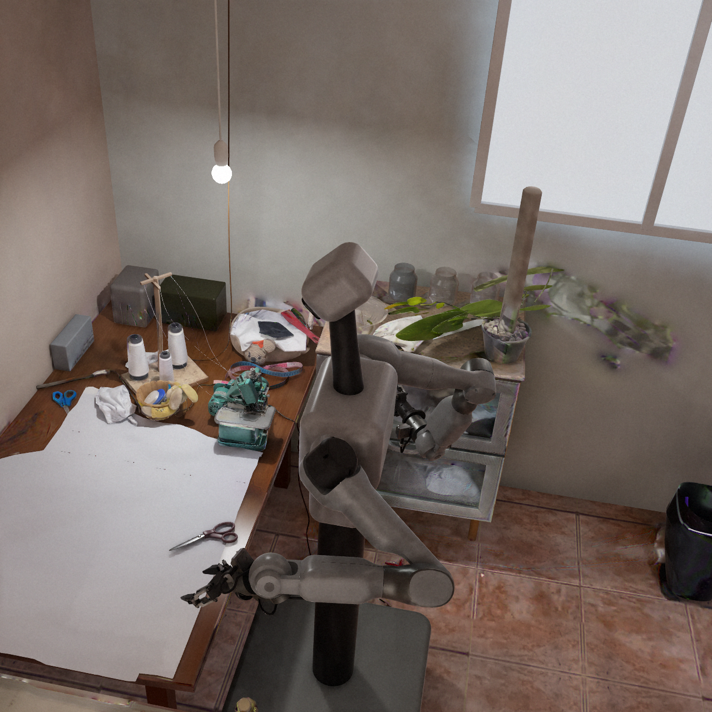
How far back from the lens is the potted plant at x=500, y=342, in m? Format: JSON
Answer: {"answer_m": 2.84}
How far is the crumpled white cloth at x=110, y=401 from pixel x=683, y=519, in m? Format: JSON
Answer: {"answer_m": 2.10}
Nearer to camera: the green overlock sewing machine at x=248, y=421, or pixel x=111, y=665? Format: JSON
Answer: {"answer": "pixel x=111, y=665"}
